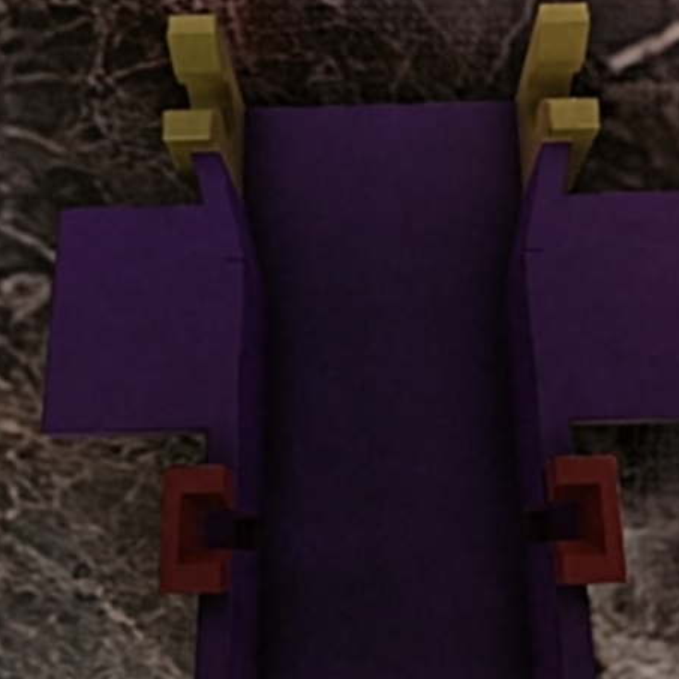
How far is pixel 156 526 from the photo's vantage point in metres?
0.155

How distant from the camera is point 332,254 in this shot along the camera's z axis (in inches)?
5.45

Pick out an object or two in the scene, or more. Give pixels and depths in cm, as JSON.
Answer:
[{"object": "trough", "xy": [454, 343], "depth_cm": 13.4}]

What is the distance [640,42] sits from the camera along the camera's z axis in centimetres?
14.6

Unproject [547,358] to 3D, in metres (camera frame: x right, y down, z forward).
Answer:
(0.026, 0.002, 0.110)

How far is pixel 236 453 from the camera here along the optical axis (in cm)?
11.0

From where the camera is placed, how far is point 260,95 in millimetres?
149

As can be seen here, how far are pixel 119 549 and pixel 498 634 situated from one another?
6.8cm

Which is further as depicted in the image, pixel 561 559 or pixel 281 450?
pixel 281 450

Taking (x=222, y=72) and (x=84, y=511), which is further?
(x=84, y=511)

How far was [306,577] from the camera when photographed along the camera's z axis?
5.01 inches

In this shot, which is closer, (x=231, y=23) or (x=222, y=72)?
(x=222, y=72)

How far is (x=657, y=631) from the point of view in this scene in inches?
5.99

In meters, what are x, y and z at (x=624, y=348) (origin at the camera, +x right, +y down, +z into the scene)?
(0.036, 0.001, 0.110)

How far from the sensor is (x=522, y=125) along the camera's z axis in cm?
13.8

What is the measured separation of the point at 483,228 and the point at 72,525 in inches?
3.39
